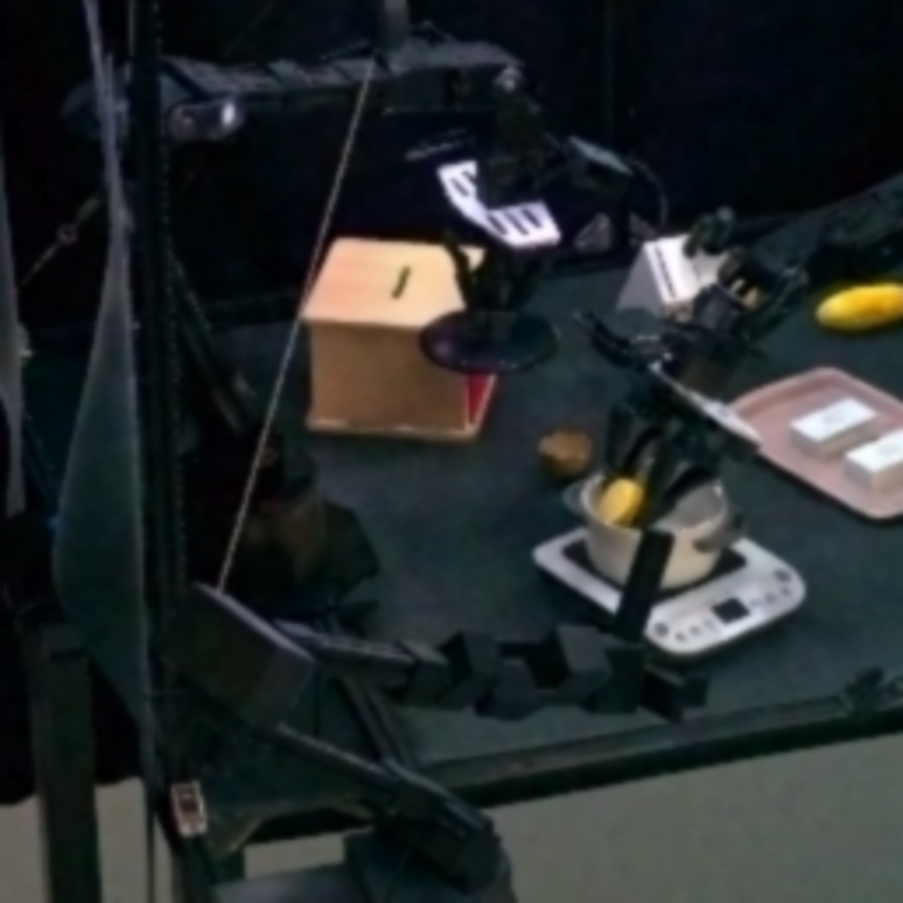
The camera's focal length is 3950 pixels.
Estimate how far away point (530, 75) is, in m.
3.591
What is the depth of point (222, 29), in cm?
350.0
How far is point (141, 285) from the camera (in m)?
2.707
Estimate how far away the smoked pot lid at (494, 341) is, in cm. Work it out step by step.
True size ≈ 11.3 cm
Edges: (420, 341), (560, 341)
Size in pixels = 560 - 420 = 140 px
Depth = focal length × true size / size in pixels = 3950 × 11.3 / 140 = 318.8 cm
